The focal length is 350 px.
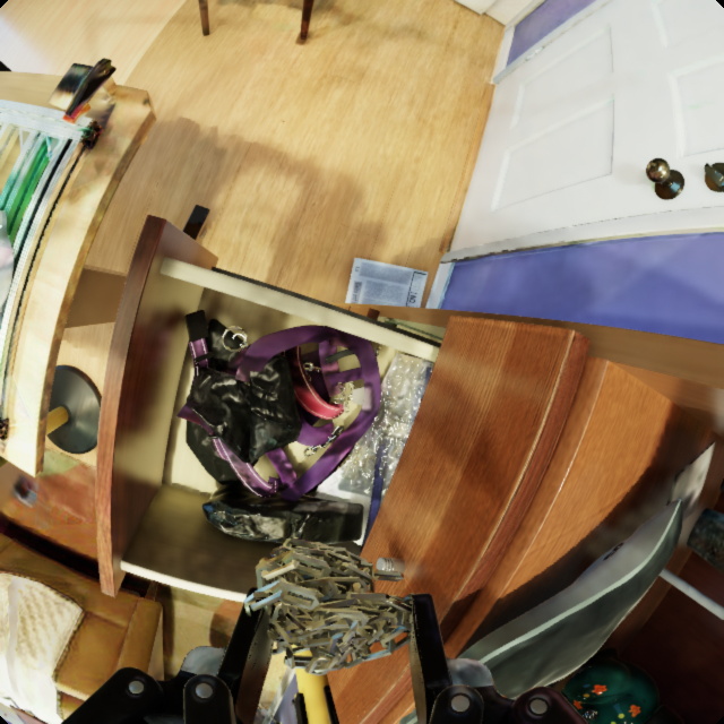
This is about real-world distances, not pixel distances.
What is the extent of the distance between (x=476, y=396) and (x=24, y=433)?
637mm

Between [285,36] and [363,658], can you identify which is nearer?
[363,658]

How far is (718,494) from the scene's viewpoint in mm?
240

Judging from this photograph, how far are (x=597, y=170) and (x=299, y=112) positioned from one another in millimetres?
1014

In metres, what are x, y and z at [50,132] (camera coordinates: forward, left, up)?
(0.276, 0.447, 0.328)

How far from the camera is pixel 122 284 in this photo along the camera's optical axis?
0.590m

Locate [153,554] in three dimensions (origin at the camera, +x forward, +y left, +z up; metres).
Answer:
(0.276, 0.215, -0.199)

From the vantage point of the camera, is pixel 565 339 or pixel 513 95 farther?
pixel 513 95

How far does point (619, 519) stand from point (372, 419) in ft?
0.968

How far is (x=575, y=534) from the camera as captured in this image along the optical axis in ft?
0.485

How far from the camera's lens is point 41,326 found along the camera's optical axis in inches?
13.96

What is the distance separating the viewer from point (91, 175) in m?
0.341

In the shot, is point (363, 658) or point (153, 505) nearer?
point (363, 658)

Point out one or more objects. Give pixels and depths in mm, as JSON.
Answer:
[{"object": "purple straps", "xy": [260, 483], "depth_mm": 383}, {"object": "black bag", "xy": [276, 406], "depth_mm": 356}, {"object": "wooden drawer", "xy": [444, 528], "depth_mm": 183}, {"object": "metal chain", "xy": [303, 614], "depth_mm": 85}]

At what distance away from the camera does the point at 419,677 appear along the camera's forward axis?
6.6 centimetres

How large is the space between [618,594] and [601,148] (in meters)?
0.917

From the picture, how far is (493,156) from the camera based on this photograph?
108.5cm

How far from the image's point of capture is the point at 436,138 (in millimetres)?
1179
